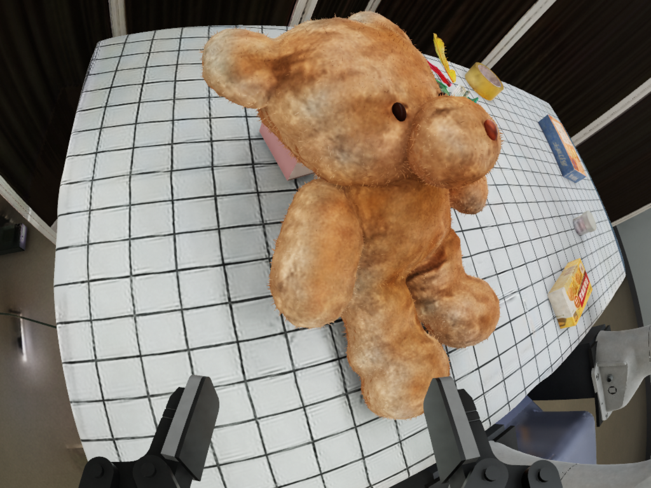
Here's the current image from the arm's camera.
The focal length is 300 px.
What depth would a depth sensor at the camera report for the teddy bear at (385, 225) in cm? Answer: 21.7 centimeters from the camera.
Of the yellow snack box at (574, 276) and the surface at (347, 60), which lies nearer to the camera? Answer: The surface at (347, 60).
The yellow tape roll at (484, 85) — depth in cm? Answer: About 59.1 centimeters.
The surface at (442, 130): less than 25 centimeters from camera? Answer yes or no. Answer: yes
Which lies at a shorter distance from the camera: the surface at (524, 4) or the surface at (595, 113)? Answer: The surface at (524, 4) is in front.
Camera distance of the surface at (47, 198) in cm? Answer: It's roughly 65.9 centimeters from the lens.
